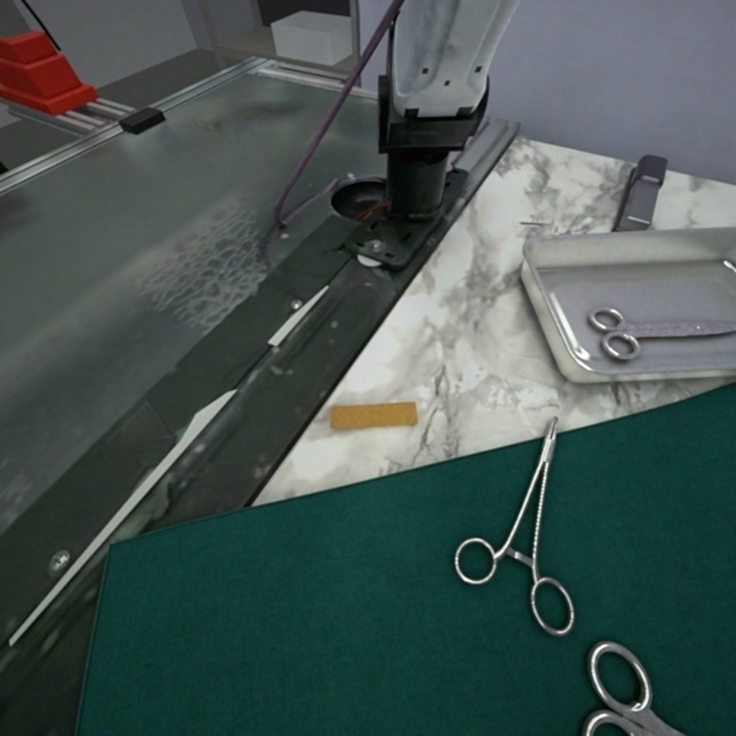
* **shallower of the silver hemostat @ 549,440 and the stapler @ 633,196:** the silver hemostat
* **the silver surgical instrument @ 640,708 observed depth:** 15.1 centimetres
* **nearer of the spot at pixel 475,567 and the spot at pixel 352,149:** the spot at pixel 475,567
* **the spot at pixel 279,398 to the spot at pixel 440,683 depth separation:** 8.9 centimetres
